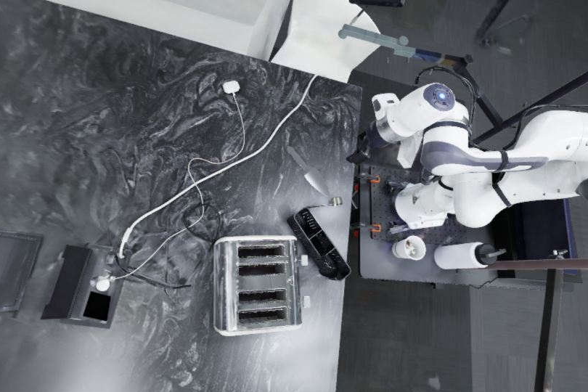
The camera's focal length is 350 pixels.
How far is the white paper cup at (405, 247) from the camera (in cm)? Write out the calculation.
True size ≈ 12.5 cm
Edge pixels: (392, 247), (425, 247)
Size in pixels = 425 − 392 = 33 px
Depth = focal length × true size / size in pixels = 350 × 12.5 / 33 = 132.6 cm
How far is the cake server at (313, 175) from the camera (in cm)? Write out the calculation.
True size ≈ 23.5 cm
Edge pixels: (289, 146), (329, 195)
Size in pixels = √((329 − 289)² + (195 − 146)²) = 63 px
Depth = focal length × true size / size in pixels = 350 × 23.5 / 63 = 130.6 cm
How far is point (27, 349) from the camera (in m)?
0.948
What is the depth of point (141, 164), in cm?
115.4
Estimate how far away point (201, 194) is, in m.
1.178
